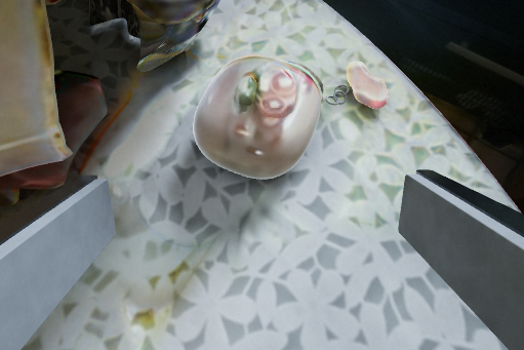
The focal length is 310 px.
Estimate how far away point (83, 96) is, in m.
0.141
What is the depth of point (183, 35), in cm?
15.5
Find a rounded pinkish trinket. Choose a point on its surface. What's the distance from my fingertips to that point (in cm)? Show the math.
Where the fingertips would meet: pixel (254, 205), depth ≈ 8.9 cm
Rounded pinkish trinket: pixel (280, 96), depth ≈ 12.4 cm
Forward = object depth - fingertip depth = 12.4 - 8.9 = 3.5 cm
Right of the fingertips ≈ 1.2 cm
Down from the fingertips ≈ -3.9 cm
Straight-line distance = √(forward² + right² + down²) = √(3.5² + 1.2² + (-3.9)²) = 5.4 cm
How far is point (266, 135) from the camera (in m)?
0.125
